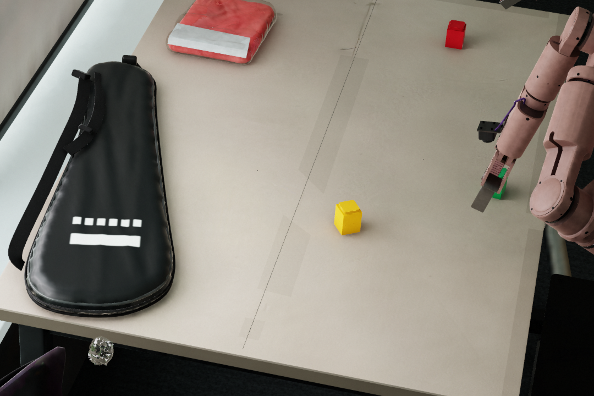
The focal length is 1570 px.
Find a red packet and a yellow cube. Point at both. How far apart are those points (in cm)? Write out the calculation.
Red packet: pixel (192, 31), depth ≈ 286.6 cm
Yellow cube: pixel (351, 220), depth ≈ 244.8 cm
Offset across the image ≈ 43.5 cm
Depth offset = 286.6 - 244.8 = 41.8 cm
Distance = sqrt(offset across the image^2 + depth offset^2) = sqrt(43.5^2 + 41.8^2) = 60.3 cm
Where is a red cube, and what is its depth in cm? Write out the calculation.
Pixel: (454, 34)
Opposite edges: (453, 48), (457, 21)
Apparent span = sqrt((457 - 453)^2 + (48 - 21)^2) = 27 px
Actual span ≈ 5.1 cm
Depth = focal length * actual span / apparent span = 1570 * 5.1 / 27 = 296.6 cm
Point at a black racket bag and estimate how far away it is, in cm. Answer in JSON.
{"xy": [87, 214], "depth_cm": 240.5}
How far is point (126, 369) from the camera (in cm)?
333.7
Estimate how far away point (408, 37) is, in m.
2.964
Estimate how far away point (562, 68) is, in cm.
222.5
